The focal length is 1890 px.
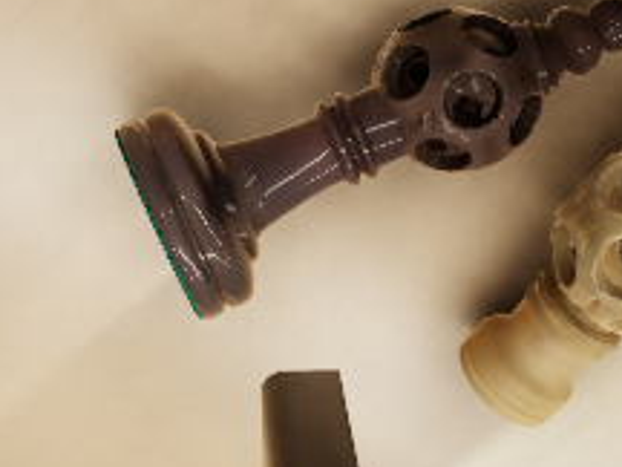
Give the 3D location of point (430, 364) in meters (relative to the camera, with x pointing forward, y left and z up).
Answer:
(0.277, -0.017, -0.019)

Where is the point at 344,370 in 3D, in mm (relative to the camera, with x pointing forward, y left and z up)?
(276, -5, -20)

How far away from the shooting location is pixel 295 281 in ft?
0.886

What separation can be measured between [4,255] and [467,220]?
0.066 meters

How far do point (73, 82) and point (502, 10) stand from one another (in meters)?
0.059

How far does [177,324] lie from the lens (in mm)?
271

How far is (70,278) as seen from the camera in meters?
0.267

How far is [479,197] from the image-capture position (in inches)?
10.56

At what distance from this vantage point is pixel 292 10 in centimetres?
25.6

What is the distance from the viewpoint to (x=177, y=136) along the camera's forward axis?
0.784 ft

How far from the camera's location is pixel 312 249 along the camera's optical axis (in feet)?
0.881

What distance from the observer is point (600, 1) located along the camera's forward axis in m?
0.250

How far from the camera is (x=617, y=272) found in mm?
247

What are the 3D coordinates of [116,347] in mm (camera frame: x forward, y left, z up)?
(271, 28, -16)
